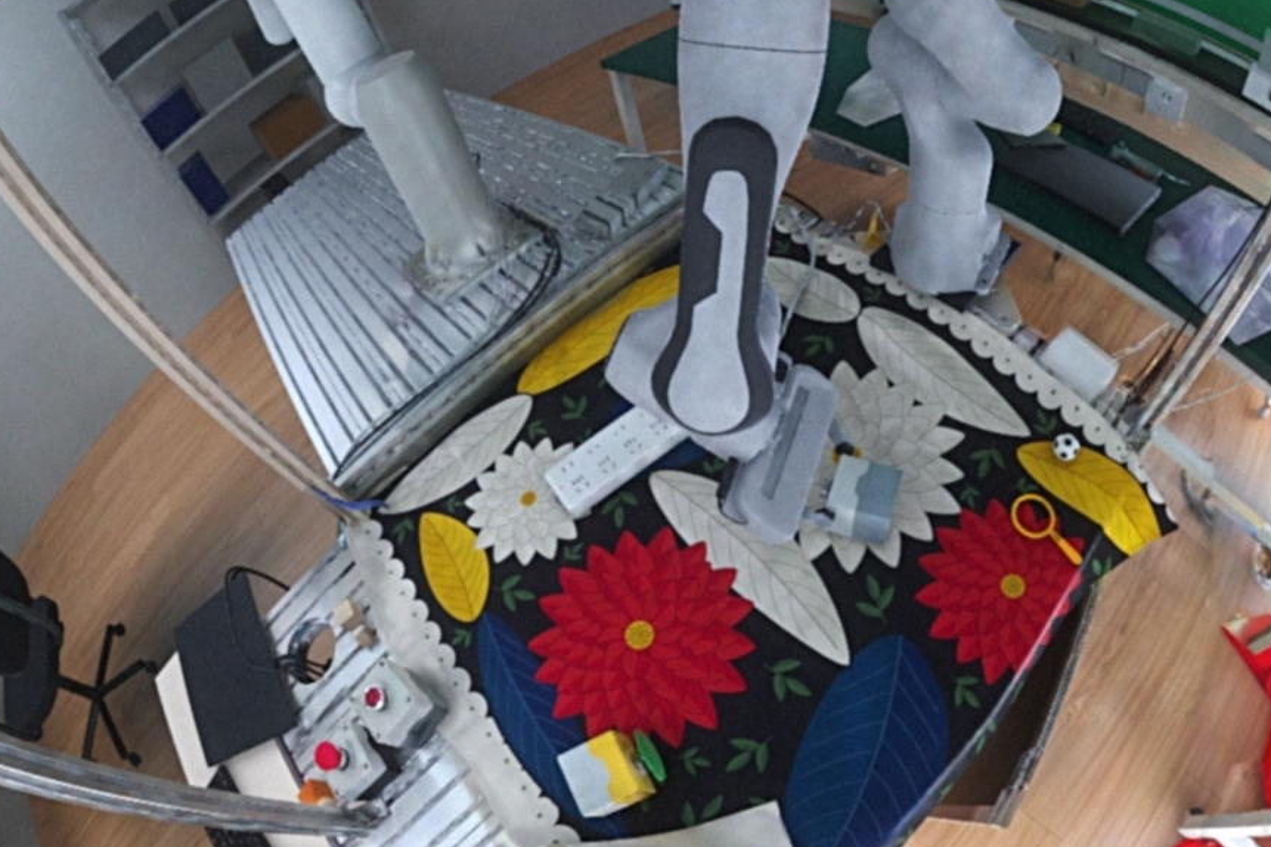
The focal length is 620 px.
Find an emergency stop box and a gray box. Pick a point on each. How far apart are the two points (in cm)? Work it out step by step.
Emergency stop box: at (349, 753), depth: about 59.6 cm
Gray box: at (865, 495), depth: about 66.8 cm
Difference in the image plane: about 67.2 cm
Depth difference = 66.8 - 59.6 = 7.2 cm
Total distance = sqrt(difference in the image plane^2 + depth difference^2) = sqrt(67.2^2 + 7.2^2) = 67.6 cm
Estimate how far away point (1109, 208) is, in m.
0.919
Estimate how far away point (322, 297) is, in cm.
103.0
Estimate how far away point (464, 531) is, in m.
0.799
